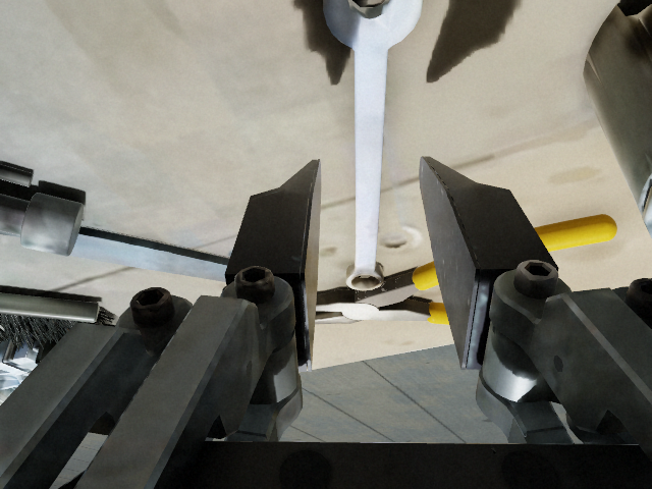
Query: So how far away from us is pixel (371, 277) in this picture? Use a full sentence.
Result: The range from the camera to pixel (371, 277) is 9in.
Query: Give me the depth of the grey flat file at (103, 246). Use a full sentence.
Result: In this image, the depth of the grey flat file at (103, 246) is roughly 8in.
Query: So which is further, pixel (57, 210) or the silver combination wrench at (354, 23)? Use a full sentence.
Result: Seen from the camera, of pixel (57, 210) and the silver combination wrench at (354, 23) the further one is pixel (57, 210).
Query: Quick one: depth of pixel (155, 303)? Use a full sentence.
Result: In this image, the depth of pixel (155, 303) is roughly 3in.
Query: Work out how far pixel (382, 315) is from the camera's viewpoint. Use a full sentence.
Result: The estimated depth of pixel (382, 315) from the camera is 10in.
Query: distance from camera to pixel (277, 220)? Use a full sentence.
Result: The camera is separated from pixel (277, 220) by 4in.
